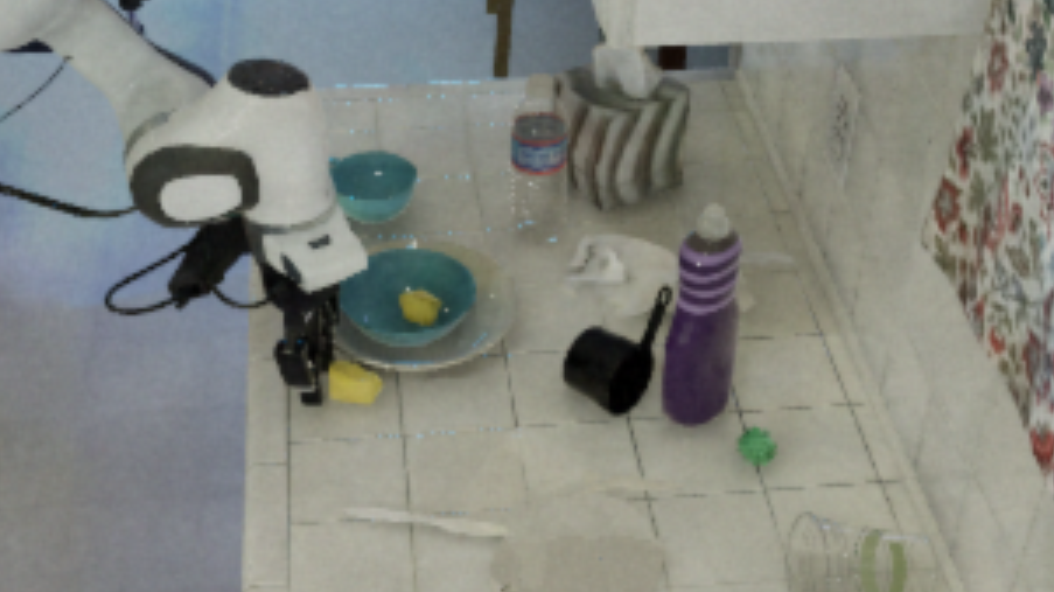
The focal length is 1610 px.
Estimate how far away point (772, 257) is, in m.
1.735
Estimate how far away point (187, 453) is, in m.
2.893
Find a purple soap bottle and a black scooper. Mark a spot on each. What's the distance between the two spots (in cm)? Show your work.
Purple soap bottle: pixel (705, 320), depth: about 149.9 cm
Black scooper: pixel (597, 362), depth: about 156.3 cm
Offset in the image plane: about 10.4 cm
Depth offset = 156.3 - 149.9 = 6.4 cm
Straight-line distance = sqrt(offset in the image plane^2 + depth offset^2) = sqrt(10.4^2 + 6.4^2) = 12.2 cm
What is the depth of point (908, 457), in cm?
153.3
